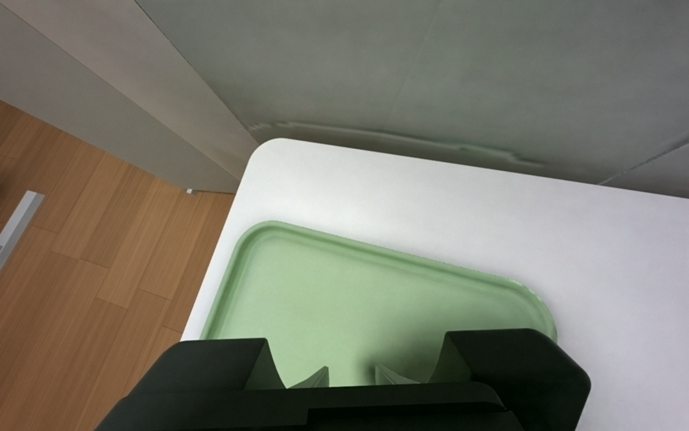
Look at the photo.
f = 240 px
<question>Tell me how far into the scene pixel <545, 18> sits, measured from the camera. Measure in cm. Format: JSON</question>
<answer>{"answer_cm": 12.6}</answer>
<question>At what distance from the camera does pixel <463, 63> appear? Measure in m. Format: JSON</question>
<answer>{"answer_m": 0.161}</answer>
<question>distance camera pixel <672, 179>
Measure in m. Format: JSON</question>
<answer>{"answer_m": 0.202}</answer>
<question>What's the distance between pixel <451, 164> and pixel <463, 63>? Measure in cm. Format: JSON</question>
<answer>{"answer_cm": 8.9}</answer>
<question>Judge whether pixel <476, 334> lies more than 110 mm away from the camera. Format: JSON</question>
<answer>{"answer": false}</answer>
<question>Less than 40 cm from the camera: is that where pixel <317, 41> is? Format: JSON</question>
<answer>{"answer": true}</answer>
